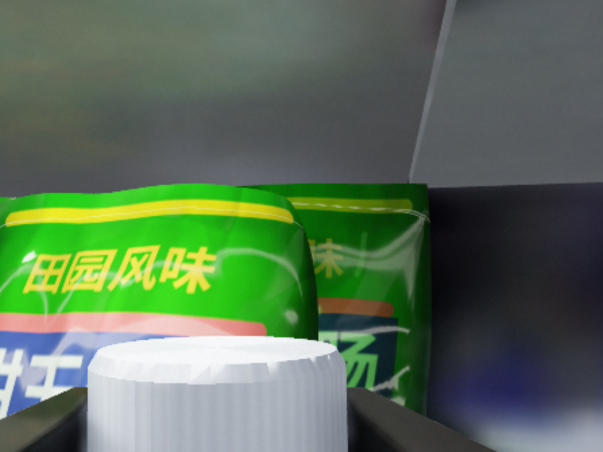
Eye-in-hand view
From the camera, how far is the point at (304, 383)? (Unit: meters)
Approximately 0.07 meters
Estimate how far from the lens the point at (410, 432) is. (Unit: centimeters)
Approximately 7 centimeters
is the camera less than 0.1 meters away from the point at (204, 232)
No
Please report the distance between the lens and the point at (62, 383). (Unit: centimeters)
Approximately 14 centimeters
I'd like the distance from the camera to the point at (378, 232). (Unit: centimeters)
Approximately 19 centimeters
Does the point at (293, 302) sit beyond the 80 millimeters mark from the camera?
Yes
